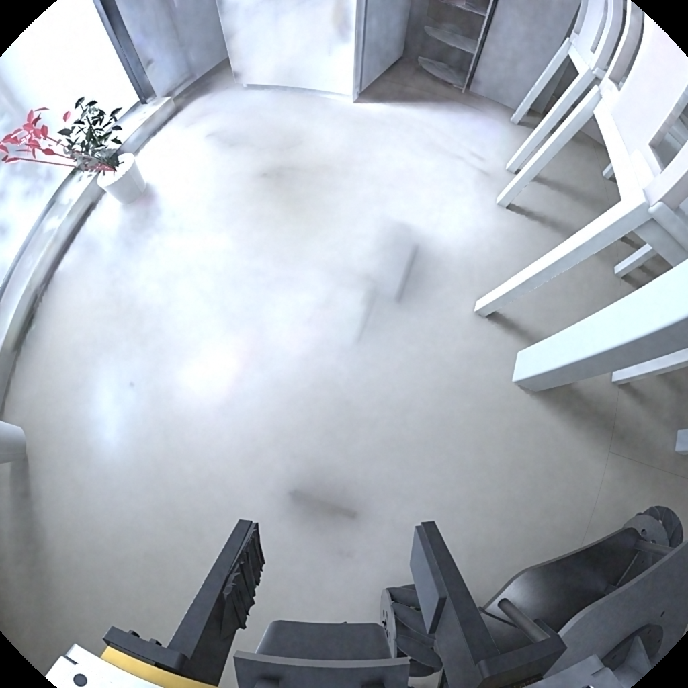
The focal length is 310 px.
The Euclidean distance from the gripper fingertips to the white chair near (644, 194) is 17.4 inches.
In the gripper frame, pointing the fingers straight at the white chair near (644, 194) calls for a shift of 13.5 inches to the right and 10.2 inches up.
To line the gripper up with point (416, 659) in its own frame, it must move 14.4 inches down.
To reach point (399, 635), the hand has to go right.
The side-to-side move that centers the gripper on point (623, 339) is 14.0 inches to the right.
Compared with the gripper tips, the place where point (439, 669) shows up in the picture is lower.
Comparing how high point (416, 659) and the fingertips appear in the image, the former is lower.
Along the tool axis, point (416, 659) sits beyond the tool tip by 4.6 inches.
